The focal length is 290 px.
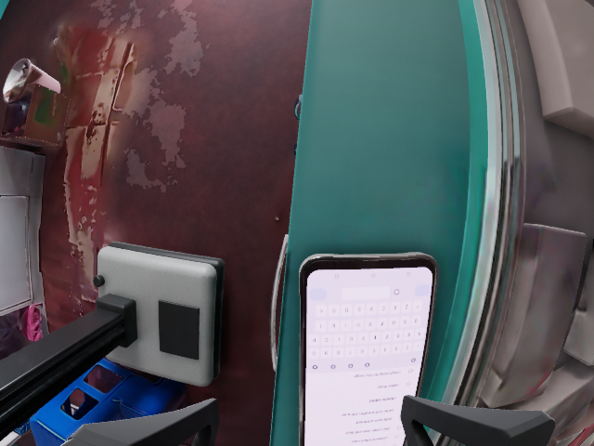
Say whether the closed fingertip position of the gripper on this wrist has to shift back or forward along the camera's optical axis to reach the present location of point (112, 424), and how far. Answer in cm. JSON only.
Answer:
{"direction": "back", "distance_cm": 5.9}

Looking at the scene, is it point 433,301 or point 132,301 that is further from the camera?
point 132,301

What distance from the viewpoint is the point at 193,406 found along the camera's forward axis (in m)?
0.097

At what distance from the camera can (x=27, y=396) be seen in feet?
1.132

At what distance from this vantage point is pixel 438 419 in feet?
0.269

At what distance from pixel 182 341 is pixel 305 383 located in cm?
88.4

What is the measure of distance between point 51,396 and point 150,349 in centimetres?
47.7

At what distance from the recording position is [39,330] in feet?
3.294

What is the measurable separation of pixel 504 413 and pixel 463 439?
0.051 feet

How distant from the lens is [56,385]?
0.454 metres

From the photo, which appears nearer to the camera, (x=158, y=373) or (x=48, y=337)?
(x=48, y=337)

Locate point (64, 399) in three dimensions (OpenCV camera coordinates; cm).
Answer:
(-87.6, 66.3, 70.3)

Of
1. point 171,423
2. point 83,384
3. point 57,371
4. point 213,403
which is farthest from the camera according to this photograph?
point 83,384

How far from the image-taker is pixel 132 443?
0.050 meters

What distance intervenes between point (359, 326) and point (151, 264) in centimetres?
89.6

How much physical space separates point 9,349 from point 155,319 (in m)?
1.207

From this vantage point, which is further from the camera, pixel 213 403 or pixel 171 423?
pixel 213 403

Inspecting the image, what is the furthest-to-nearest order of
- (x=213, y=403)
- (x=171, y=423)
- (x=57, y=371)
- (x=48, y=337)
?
(x=48, y=337) → (x=57, y=371) → (x=213, y=403) → (x=171, y=423)

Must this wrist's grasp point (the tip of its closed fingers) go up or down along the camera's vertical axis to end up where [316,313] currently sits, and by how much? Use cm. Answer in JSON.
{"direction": "up", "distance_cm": 4.2}

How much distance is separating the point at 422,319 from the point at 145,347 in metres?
1.046

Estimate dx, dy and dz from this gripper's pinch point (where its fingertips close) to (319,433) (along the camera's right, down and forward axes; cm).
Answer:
(0.8, 4.5, 3.5)

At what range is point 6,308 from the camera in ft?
2.681

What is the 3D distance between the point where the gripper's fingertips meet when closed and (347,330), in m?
0.049

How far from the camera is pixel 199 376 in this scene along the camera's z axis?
0.894 meters

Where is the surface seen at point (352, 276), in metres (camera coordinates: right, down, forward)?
(0.028, 0.027, 0.146)

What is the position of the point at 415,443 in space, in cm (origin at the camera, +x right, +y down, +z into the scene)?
(5.2, 9.6, 9.4)

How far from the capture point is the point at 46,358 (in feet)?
1.470
